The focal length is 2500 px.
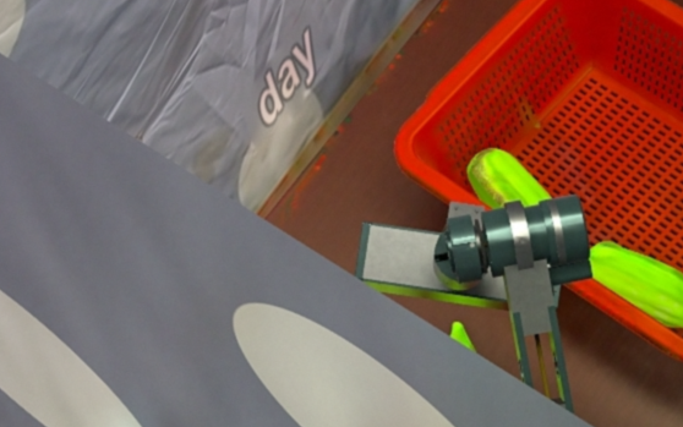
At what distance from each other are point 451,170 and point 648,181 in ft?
0.564

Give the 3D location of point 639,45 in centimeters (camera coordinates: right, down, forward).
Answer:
(25.9, -14.6, 217.4)

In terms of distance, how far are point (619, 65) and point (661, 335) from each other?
32.6 cm

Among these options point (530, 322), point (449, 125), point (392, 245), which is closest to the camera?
point (530, 322)

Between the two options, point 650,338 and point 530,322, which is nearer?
point 530,322

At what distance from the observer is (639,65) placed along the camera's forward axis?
2188mm

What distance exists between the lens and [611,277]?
207.4cm

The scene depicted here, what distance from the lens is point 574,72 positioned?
222.0 centimetres

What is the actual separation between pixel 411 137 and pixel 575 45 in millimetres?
200

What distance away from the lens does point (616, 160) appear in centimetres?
218.0

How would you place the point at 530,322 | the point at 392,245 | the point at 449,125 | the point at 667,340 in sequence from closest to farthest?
1. the point at 530,322
2. the point at 392,245
3. the point at 667,340
4. the point at 449,125

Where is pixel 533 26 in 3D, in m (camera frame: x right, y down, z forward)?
(0.165, -0.162, 2.158)

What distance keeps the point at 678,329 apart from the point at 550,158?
20.5cm

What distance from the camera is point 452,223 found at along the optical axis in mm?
1694

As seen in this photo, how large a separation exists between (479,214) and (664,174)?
305mm

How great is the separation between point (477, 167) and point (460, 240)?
1.529 ft

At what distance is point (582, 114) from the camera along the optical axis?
2.209 metres

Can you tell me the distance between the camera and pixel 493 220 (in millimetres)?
1690

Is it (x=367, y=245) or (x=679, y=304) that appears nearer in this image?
(x=367, y=245)

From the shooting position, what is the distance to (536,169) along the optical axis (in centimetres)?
218.6

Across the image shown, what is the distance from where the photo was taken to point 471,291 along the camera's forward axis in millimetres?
1833

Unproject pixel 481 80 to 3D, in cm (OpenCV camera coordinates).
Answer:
(12.0, -11.4, 213.6)

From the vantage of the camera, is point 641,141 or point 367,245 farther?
point 641,141
